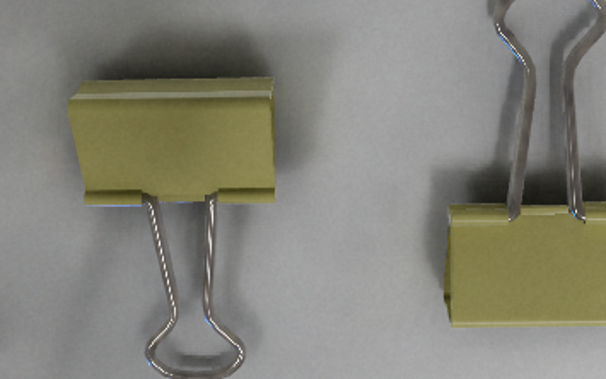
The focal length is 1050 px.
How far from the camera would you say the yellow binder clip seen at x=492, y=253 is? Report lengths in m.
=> 0.140
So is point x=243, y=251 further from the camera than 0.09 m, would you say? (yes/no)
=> yes
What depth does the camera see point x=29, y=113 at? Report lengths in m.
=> 0.143
